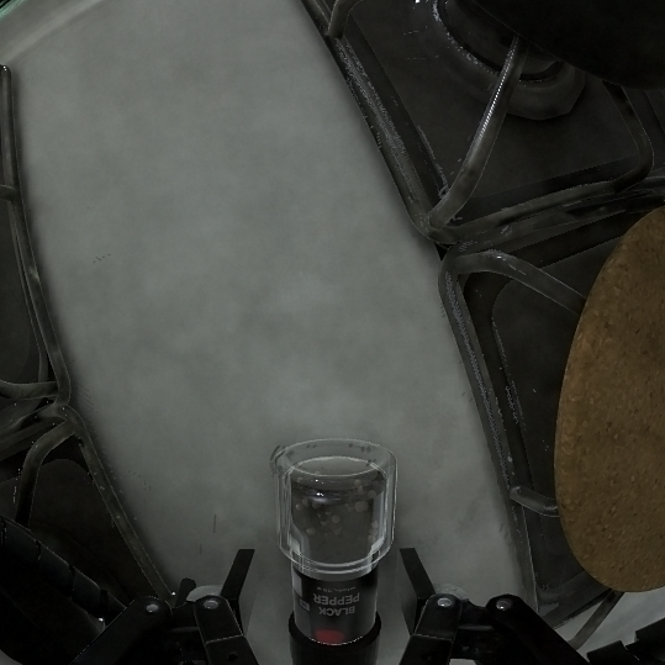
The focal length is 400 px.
What's the as-the-crow-flies distance from the spice grinder at (357, 510) to the point at (650, 364)?
Answer: Estimated: 11.7 centimeters.
Q: distance between the point at (499, 459) and the grate at (41, 452)?
Answer: About 19.1 centimeters.
Is the spice grinder at (357, 510) more distant from the camera than 26 centimeters?
Answer: no
